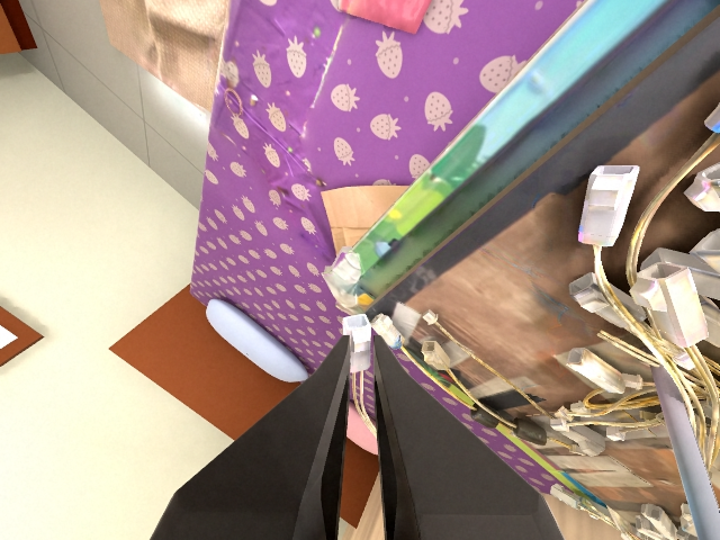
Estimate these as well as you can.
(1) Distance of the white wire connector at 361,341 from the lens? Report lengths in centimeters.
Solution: 10.8 centimeters
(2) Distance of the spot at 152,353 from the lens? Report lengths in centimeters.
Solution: 135.1 centimeters
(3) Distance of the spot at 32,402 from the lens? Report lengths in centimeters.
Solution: 116.5 centimeters
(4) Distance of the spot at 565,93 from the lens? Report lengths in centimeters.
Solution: 9.9 centimeters
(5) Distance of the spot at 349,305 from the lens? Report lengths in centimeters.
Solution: 26.5 centimeters
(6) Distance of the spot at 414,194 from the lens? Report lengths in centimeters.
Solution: 15.6 centimeters
